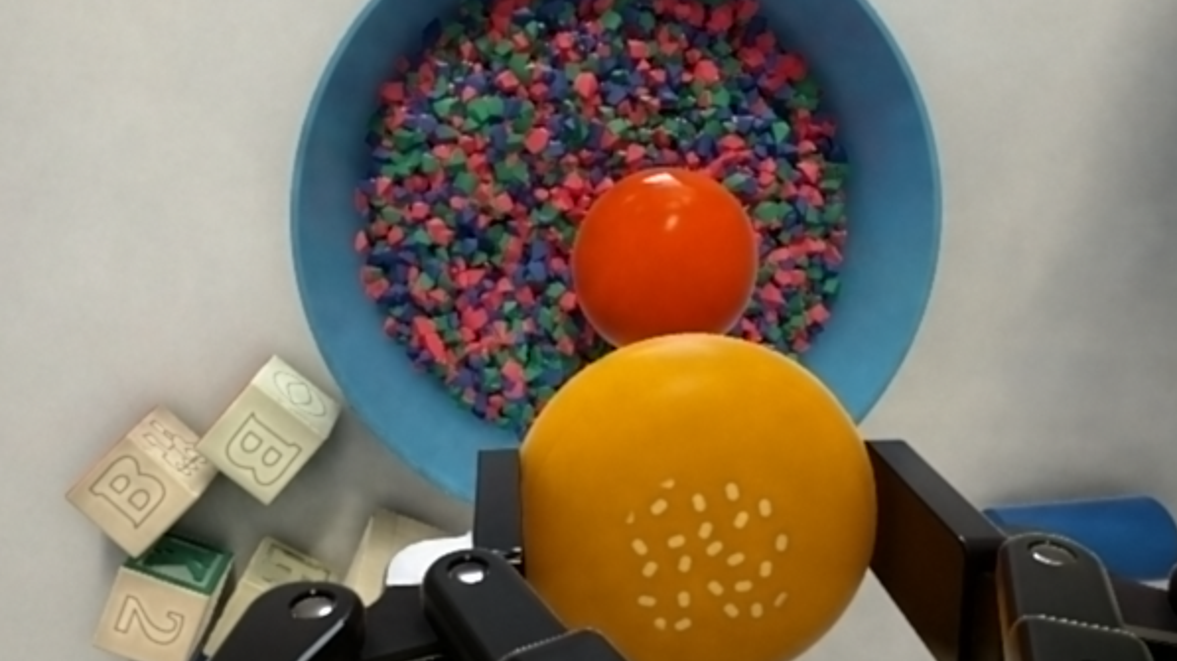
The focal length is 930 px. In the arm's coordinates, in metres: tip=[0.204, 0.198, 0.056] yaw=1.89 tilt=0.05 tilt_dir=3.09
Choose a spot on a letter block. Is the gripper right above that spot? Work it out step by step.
Letter block: pixel (174, 478)
Going straight down, the gripper lands at: (602, 330)
Gap right in the picture ≈ -0.134 m
Gap up in the picture ≈ -0.045 m
Picture right, in the arm's axes = (cos(yaw), sin(yaw)) = (cos(1.89), sin(1.89)) = (-0.314, 0.949)
Picture up, in the arm's axes = (-sin(yaw), cos(yaw)) = (-0.949, -0.314)
Move = gap right · picture right + gap up · picture up = -0.134 · (-0.314, 0.949) + (-0.045) · (-0.949, -0.314) = (0.085, -0.113) m
New position = tip + move = (0.204, 0.198) + (0.085, -0.113) = (0.289, 0.085) m
Distance to move = √(0.085² + (-0.113)²) = 0.141 m
Lined up (within 0.02 m)? 0.141 ≥ 0.02, so no
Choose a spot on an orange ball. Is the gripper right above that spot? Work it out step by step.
Orange ball: pixel (639, 239)
Going straight down, the gripper lands at: (602, 330)
Gap right in the picture ≈ 0.003 m
Gap up in the picture ≈ 0.035 m
Picture right, in the arm's axes = (cos(yaw), sin(yaw)) = (cos(1.89), sin(1.89)) = (-0.314, 0.949)
Picture up, in the arm's axes = (-sin(yaw), cos(yaw)) = (-0.949, -0.314)
Move = gap right · picture right + gap up · picture up = 0.003 · (-0.314, 0.949) + 0.035 · (-0.949, -0.314) = (-0.034, -0.008) m
New position = tip + move = (0.204, 0.198) + (-0.034, -0.008) = (0.170, 0.190) m
Distance to move = √((-0.034)² + (-0.008)²) = 0.035 m
Lined up (within 0.02 m)? 0.035 ≥ 0.02, so no
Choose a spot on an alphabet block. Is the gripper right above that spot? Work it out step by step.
Alphabet block: pixel (286, 433)
Going straight down, the gripper lands at: (602, 330)
Gap right in the picture ≈ -0.099 m
Gap up in the picture ≈ -0.032 m
Picture right, in the arm's axes = (cos(yaw), sin(yaw)) = (cos(1.89), sin(1.89)) = (-0.314, 0.949)
Picture up, in the arm's axes = (-sin(yaw), cos(yaw)) = (-0.949, -0.314)
Move = gap right · picture right + gap up · picture up = -0.099 · (-0.314, 0.949) + (-0.032) · (-0.949, -0.314) = (0.061, -0.084) m
New position = tip + move = (0.204, 0.198) + (0.061, -0.084) = (0.265, 0.114) m
Distance to move = √(0.061² + (-0.084)²) = 0.104 m
Lined up (within 0.02 m)? 0.104 ≥ 0.02, so no
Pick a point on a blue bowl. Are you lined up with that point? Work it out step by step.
Blue bowl: pixel (901, 180)
Going straight down, the gripper lands at: (602, 330)
Gap right in the picture ≈ 0.081 m
Gap up in the picture ≈ 0.046 m
Picture right, in the arm's axes = (cos(yaw), sin(yaw)) = (cos(1.89), sin(1.89)) = (-0.314, 0.949)
Picture up, in the arm's axes = (-sin(yaw), cos(yaw)) = (-0.949, -0.314)
Move = gap right · picture right + gap up · picture up = 0.081 · (-0.314, 0.949) + 0.046 · (-0.949, -0.314) = (-0.069, 0.062) m
New position = tip + move = (0.204, 0.198) + (-0.069, 0.062) = (0.135, 0.260) m
Distance to move = √((-0.069)² + 0.062²) = 0.093 m
Lined up (within 0.02 m)? 0.093 ≥ 0.02, so no
